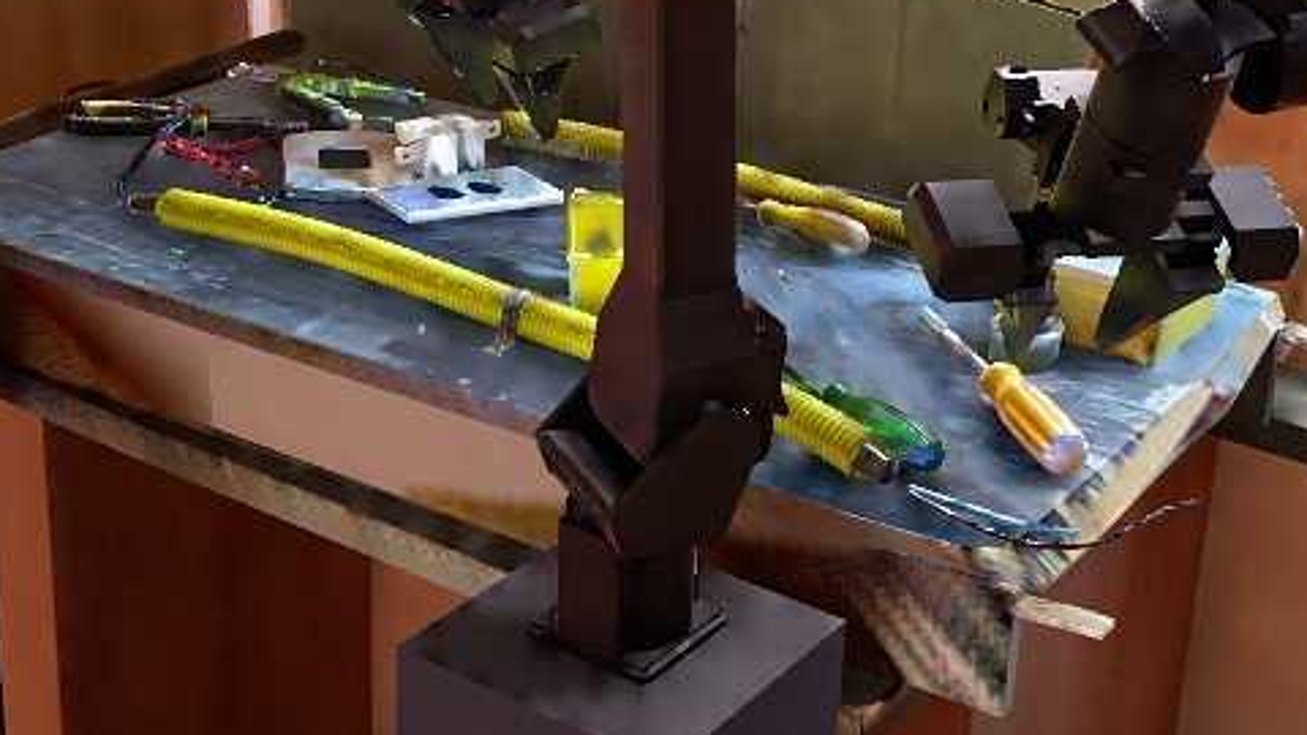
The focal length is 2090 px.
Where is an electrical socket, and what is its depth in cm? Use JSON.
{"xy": [447, 153], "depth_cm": 143.3}
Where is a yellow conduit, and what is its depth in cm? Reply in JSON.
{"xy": [270, 235], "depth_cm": 126.9}
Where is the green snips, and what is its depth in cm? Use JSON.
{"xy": [311, 96], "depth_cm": 155.1}
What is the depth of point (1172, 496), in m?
1.421
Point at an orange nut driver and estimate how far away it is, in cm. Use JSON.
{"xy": [995, 387], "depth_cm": 111.5}
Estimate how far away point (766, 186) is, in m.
1.378
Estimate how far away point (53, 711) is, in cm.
174.9
